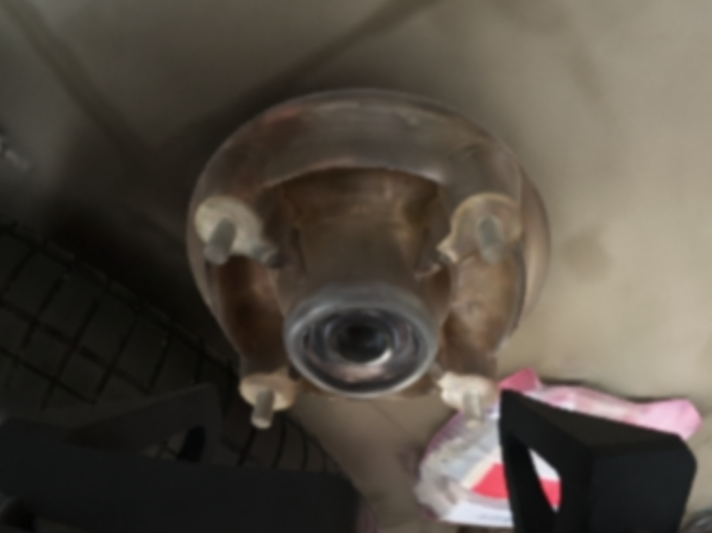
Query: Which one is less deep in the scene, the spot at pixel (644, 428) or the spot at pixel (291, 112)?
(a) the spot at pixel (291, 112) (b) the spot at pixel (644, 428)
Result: b
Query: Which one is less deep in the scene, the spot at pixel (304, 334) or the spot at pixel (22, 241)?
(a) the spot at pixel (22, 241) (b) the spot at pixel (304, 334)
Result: b
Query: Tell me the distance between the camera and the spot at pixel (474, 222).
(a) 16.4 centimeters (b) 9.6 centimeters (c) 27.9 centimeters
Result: a
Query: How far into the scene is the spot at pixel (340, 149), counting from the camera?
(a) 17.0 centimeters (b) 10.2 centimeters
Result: a
